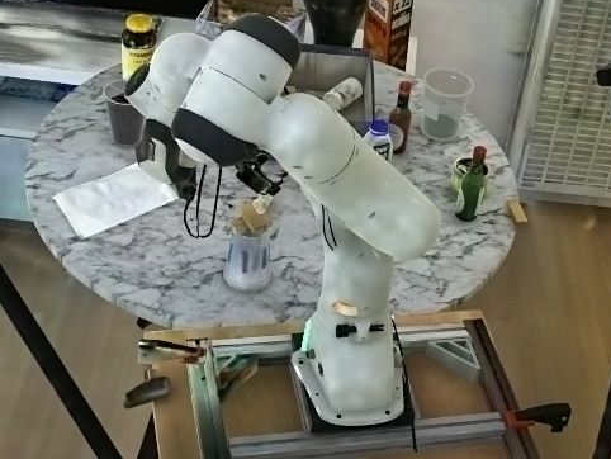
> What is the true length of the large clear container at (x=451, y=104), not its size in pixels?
~0.6 ft
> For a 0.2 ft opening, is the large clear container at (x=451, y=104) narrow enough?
no
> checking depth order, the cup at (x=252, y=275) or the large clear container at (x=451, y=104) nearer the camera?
the cup
